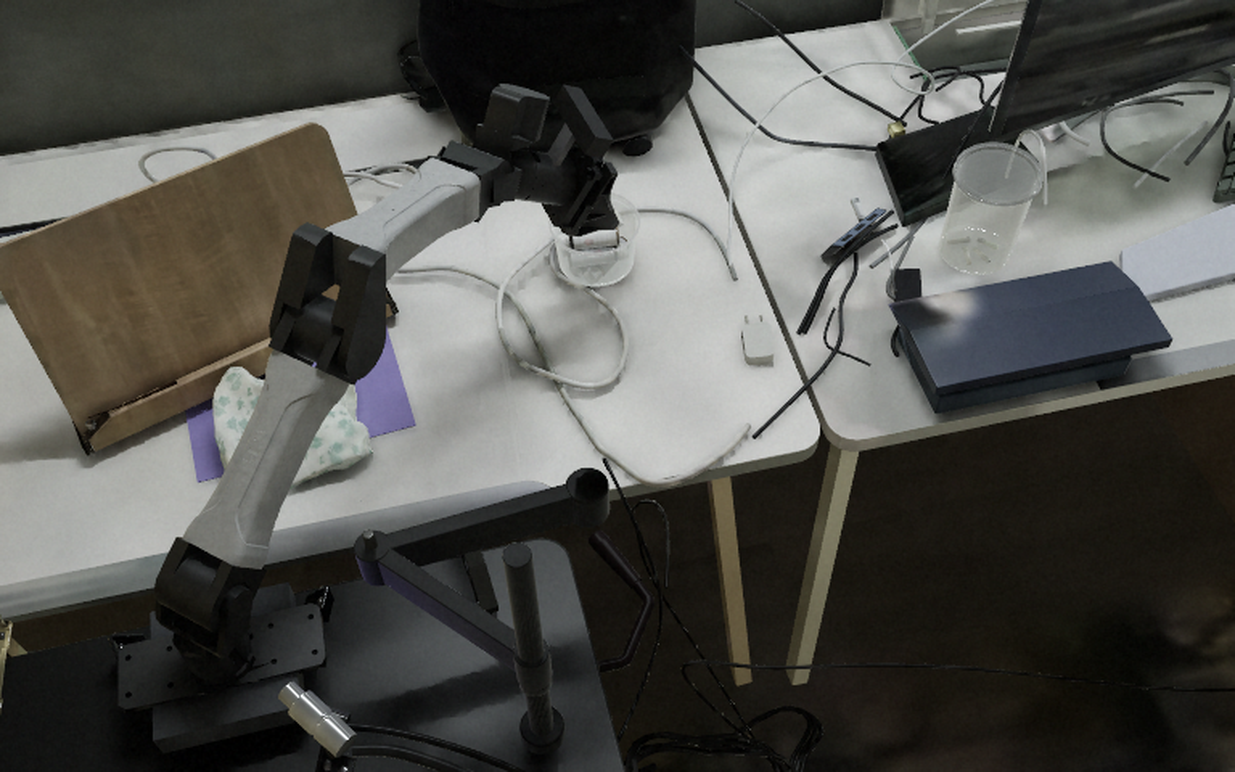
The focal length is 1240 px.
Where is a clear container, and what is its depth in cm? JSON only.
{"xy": [994, 237], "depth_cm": 156.6}
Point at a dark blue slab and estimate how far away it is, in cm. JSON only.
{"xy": [1081, 298], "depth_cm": 153.0}
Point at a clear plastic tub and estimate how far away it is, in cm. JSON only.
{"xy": [568, 258], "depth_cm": 158.6}
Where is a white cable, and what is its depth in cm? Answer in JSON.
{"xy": [570, 406], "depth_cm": 149.2}
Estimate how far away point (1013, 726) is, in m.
2.000
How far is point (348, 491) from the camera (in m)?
1.431
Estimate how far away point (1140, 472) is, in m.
2.297
